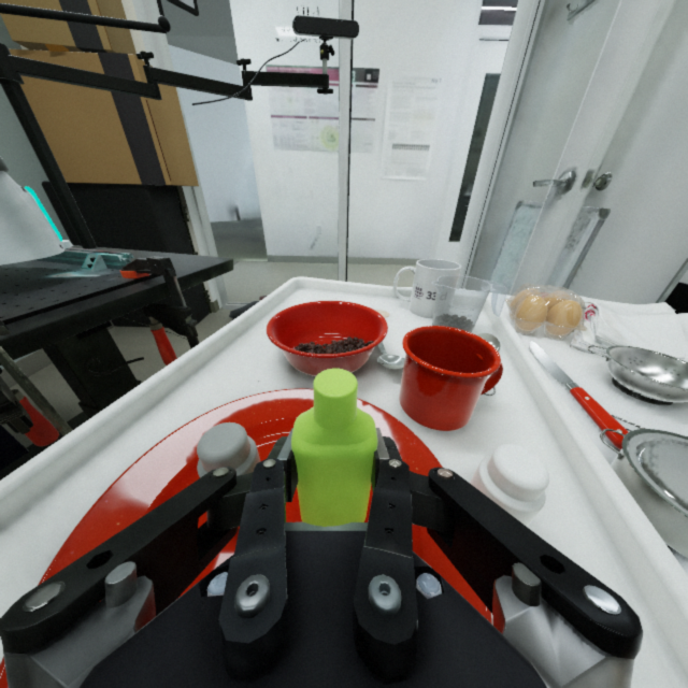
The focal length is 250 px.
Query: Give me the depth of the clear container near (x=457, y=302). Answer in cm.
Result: 39.1
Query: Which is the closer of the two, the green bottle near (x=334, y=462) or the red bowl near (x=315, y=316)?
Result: green bottle
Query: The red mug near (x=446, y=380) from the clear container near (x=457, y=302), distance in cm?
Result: 21.1
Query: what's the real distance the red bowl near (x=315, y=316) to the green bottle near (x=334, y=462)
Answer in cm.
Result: 31.1
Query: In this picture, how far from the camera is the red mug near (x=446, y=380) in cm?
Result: 22.3
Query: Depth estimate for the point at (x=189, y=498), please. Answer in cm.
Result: 8.8
